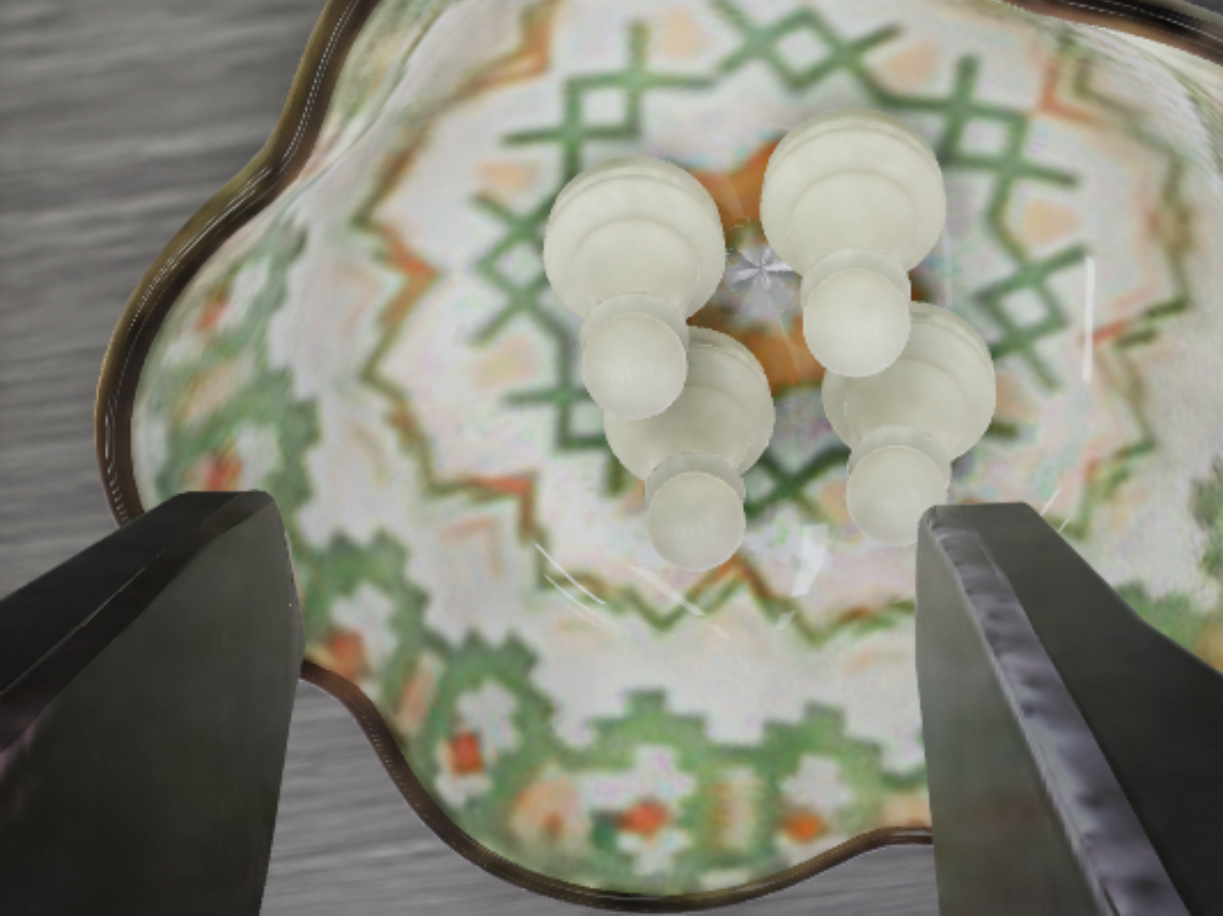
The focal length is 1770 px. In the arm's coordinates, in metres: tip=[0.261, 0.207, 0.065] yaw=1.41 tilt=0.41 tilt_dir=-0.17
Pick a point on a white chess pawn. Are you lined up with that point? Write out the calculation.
White chess pawn: at (847, 253)
Spot straight below the gripper: (641, 326)
Offset right in the image ≈ 0.017 m
Offset up in the image ≈ 0.013 m
Image right, in the arm's axes = (cos(yaw), sin(yaw)) = (cos(1.41), sin(1.41)) = (0.160, 0.987)
Image up, in the arm's axes = (-sin(yaw), cos(yaw)) = (-0.987, 0.160)
Move = offset right × image right + offset up × image up = 0.017 × (0.160, 0.987) + 0.013 × (-0.987, 0.160) = (-0.010, 0.019) m
Goal = tip + move = (0.261, 0.207) + (-0.010, 0.019) = (0.251, 0.226) m
Distance to move = √((-0.010)² + 0.019²) = 0.021 m
Lined up (within 0.02 m)? 0.021 ≥ 0.02, so no
